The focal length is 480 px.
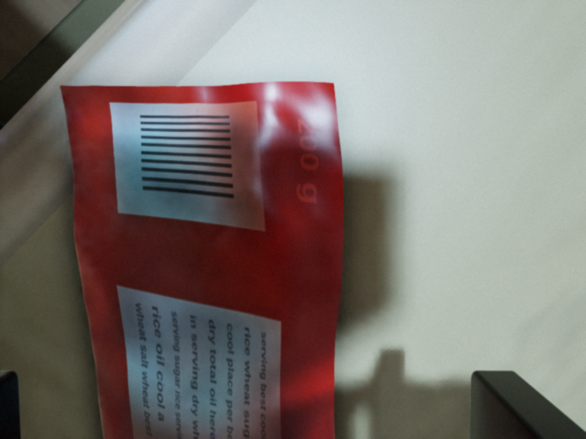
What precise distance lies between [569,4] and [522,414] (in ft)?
0.406

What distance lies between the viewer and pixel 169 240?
0.114 metres

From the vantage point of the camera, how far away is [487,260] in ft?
0.459

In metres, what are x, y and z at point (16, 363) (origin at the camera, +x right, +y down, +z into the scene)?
(-0.076, 0.039, 0.132)

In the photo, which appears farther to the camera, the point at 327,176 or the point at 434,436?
the point at 434,436

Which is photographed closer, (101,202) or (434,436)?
(101,202)

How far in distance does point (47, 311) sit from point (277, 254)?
69 mm

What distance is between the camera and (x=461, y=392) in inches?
5.57

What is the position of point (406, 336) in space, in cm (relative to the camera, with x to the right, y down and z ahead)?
(3.3, 3.4, 13.9)

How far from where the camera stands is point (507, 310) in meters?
0.141

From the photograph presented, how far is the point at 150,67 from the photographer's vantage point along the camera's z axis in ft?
0.428

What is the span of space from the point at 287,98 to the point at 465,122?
0.057 m

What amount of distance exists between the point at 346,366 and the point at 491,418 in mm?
68

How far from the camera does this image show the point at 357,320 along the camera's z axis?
0.138 m

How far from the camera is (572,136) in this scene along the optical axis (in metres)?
0.140

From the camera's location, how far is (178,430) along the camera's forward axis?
0.118 m
